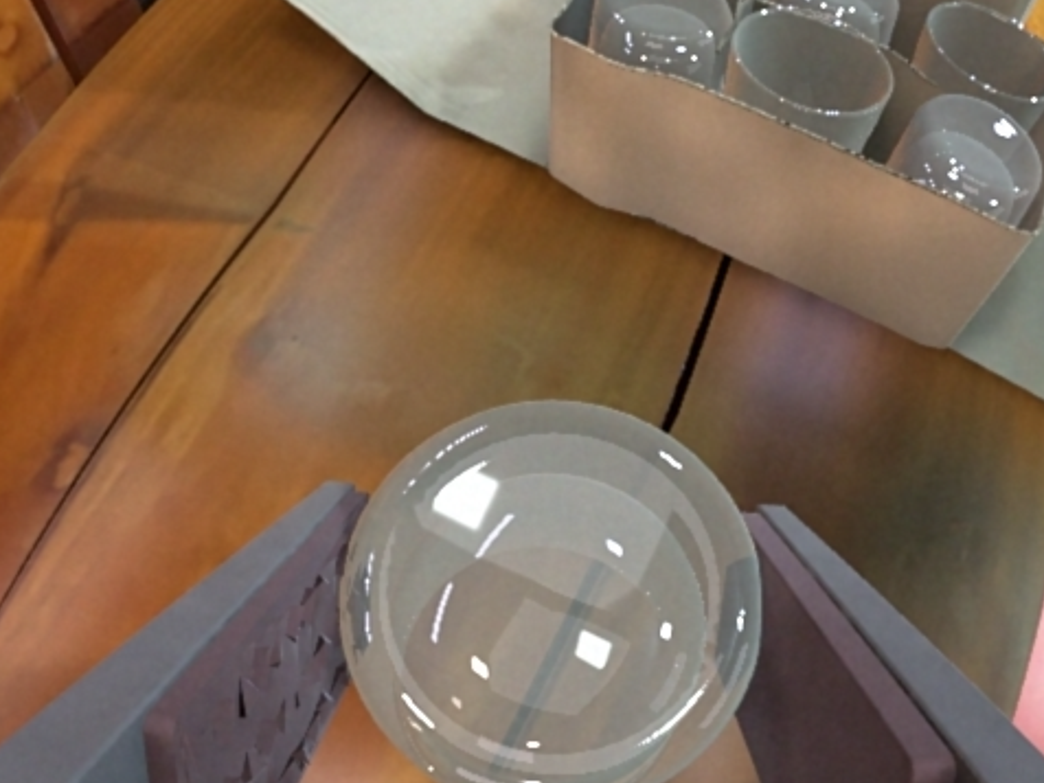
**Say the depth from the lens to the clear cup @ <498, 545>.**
8.0 cm

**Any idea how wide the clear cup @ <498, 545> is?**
4.0 cm

